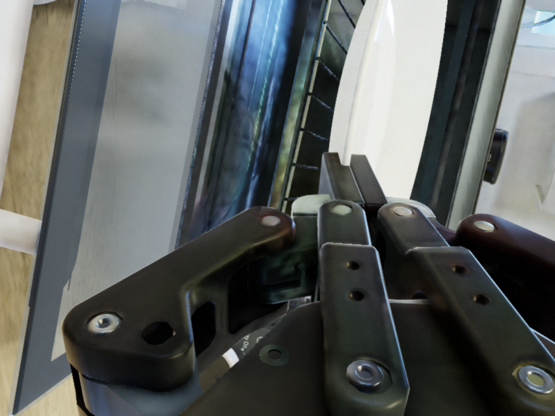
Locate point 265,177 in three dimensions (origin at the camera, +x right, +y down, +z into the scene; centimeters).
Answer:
(-1.1, -2.8, 47.3)

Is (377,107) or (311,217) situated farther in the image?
(377,107)

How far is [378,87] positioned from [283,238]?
14.6 centimetres

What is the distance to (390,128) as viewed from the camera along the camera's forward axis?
0.287m

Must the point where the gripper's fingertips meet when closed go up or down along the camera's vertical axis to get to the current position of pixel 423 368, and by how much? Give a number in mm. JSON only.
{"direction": "down", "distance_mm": 37}

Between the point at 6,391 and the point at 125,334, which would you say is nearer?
the point at 125,334

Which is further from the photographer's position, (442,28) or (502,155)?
(502,155)

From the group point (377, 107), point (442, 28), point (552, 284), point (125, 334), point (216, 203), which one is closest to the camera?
point (125, 334)

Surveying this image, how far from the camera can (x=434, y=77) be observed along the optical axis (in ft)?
0.978

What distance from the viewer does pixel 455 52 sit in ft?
1.291

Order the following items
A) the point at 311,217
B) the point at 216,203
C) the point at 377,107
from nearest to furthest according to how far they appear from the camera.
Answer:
the point at 311,217 < the point at 377,107 < the point at 216,203

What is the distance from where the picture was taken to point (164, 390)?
0.280 feet

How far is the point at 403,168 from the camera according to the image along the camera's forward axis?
30.1cm

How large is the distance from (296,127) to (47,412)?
233 mm

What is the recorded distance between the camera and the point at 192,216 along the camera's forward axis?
35.7cm

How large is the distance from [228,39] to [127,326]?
0.961 feet

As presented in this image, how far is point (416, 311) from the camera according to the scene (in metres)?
0.100

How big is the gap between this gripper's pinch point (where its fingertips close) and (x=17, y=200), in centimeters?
16.3

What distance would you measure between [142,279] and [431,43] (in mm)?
237

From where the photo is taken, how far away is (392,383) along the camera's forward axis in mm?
75

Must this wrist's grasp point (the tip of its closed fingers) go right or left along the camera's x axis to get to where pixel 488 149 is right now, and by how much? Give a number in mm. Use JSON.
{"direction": "right", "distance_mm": 103}

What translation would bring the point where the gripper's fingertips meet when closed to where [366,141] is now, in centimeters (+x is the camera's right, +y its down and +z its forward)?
(2.1, -2.2, 7.0)

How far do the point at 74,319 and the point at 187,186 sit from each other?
0.764 ft

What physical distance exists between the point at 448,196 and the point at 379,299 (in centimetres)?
43.3

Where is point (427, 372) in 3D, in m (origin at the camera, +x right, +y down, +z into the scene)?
(0.025, 0.027, 0.086)

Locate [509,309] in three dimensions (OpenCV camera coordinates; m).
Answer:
(0.040, 0.018, 0.091)

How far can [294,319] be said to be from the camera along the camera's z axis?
0.314 ft
